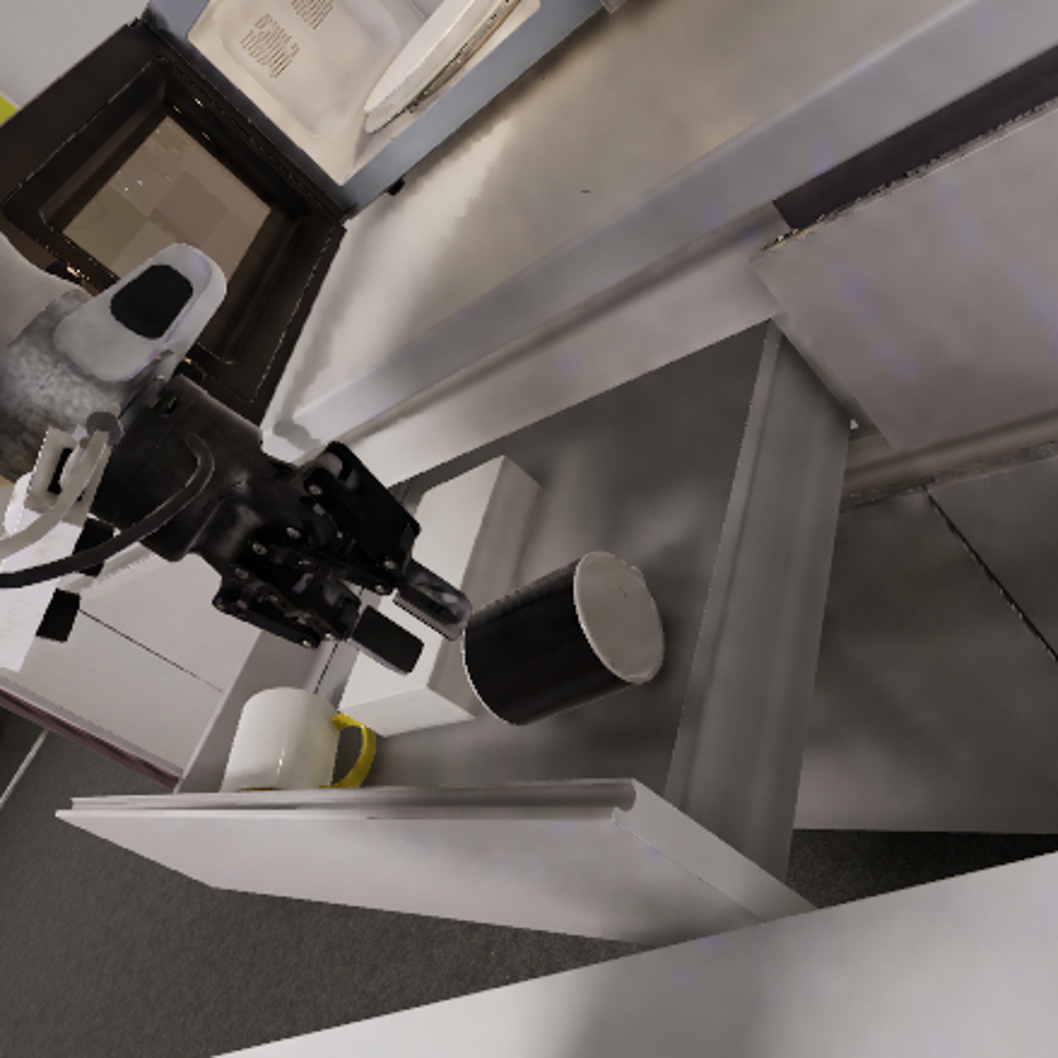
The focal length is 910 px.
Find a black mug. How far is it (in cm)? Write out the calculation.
Location: (596, 613)
Opposite edges: (470, 680), (653, 602)
Size in the image = √((653 - 470)² + (680 - 602)²) = 199 px
Real size ≈ 12.1 cm
Distance = focal length · real size / size in the image = 910 · 12.1 / 199 = 55.3 cm
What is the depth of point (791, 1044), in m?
0.307
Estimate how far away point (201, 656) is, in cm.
121.5
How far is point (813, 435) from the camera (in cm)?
51.8
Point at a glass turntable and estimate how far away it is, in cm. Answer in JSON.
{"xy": [384, 121], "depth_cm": 78.9}
